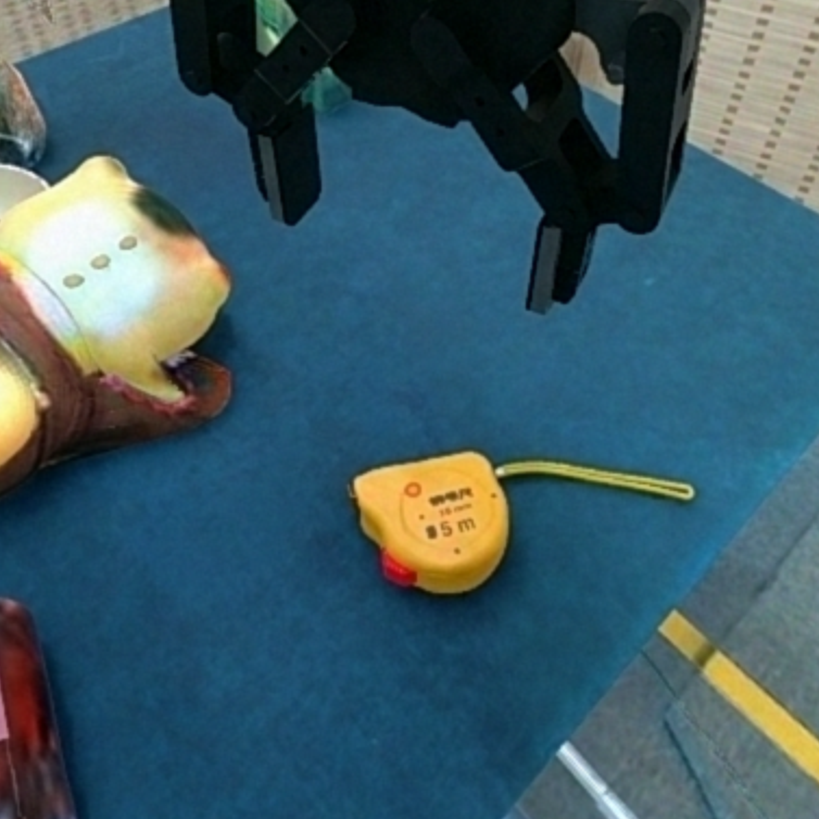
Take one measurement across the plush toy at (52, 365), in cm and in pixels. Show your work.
Physical size ≈ 14.0 cm
Endpoints: (5, 215), (81, 457)
Size in pixels = sqrt((81 - 5)^2 + (457 - 215)^2) = 254 px
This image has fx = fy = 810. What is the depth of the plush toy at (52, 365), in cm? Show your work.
Distance from the camera = focal length * physical size / size in pixels = 810 * 14.0 / 254 = 44.6 cm
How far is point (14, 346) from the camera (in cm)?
40.9
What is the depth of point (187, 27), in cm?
22.9
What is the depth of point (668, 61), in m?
0.18
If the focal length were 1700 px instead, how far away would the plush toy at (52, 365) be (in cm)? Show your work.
Distance from the camera = focal length * physical size / size in pixels = 1700 * 14.0 / 254 = 93.7 cm
